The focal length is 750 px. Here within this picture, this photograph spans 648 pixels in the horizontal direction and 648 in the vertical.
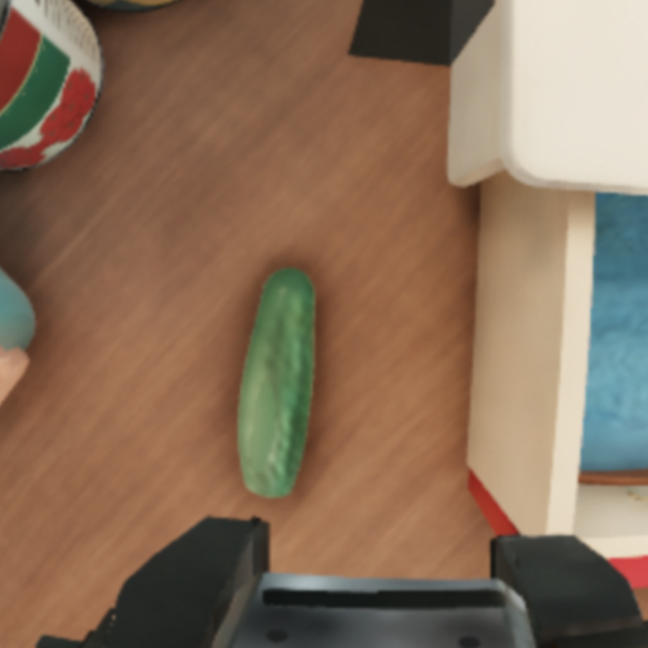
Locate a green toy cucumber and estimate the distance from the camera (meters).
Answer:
(281, 441), 0.223 meters

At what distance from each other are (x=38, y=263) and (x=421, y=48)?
144 millimetres

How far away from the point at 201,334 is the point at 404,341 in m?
0.064

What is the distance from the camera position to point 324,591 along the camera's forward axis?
68mm

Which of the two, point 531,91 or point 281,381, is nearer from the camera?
point 531,91

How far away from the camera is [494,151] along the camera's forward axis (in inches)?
6.51

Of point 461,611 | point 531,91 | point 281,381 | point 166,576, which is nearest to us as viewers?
point 461,611

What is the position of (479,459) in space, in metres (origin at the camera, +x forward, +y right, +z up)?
(0.224, 0.046, -0.042)

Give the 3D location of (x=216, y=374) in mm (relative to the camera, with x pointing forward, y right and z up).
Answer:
(239, -34, -16)

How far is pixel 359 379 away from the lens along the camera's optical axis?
0.239m

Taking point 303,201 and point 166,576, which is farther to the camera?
point 303,201

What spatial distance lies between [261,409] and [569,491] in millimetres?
98

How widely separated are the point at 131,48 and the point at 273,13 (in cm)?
4.9

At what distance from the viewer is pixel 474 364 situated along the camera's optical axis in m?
0.236

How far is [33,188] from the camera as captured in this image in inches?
9.18

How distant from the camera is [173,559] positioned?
4.48 inches

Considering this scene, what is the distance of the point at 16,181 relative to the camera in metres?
0.233

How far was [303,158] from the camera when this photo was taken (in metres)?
0.233
